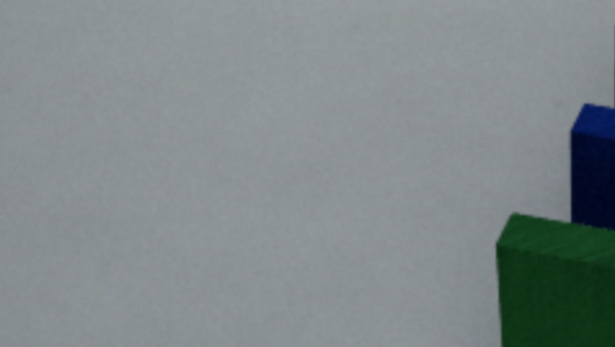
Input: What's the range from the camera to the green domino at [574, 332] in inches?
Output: 8.5 inches or so.
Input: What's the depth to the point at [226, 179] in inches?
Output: I'd say 11.7 inches.
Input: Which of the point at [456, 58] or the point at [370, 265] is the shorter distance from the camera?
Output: That would be the point at [370, 265].
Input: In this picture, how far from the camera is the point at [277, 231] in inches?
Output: It's about 11.2 inches away.
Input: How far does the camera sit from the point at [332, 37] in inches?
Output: It's roughly 13.1 inches from the lens.
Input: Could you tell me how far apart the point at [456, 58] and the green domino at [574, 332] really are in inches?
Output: Best guess: 4.6 inches.
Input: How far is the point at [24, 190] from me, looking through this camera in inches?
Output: Close to 11.9 inches.
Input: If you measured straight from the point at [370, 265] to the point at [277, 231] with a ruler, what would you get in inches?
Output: About 0.8 inches apart.
